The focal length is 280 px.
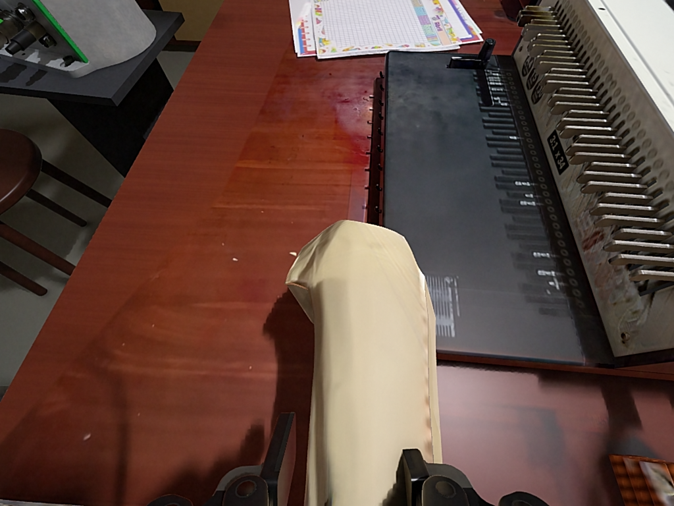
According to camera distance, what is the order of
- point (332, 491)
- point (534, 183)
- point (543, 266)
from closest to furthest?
point (332, 491) < point (543, 266) < point (534, 183)

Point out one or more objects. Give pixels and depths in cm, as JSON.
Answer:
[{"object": "stool", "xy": [15, 172], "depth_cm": 67.0}]

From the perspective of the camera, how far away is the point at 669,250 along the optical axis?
156 mm

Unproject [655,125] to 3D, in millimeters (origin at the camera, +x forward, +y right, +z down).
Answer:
(172, 194, -78)

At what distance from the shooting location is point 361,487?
0.303 feet

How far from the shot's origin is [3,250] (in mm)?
1098

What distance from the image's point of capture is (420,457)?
0.094 m

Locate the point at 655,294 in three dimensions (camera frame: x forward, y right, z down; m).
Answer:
(0.165, 0.186, 0.024)

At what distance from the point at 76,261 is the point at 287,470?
137.2 cm

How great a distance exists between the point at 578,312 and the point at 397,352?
172 millimetres

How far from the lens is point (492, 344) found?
0.630 feet

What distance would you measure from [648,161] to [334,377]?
0.229m

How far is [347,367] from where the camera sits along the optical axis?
0.113 metres

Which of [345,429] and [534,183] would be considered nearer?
[345,429]

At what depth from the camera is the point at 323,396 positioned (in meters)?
0.114

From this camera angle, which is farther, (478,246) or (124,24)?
(124,24)

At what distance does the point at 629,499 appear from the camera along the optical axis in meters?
0.177

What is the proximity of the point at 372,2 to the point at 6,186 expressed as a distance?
87.9 centimetres
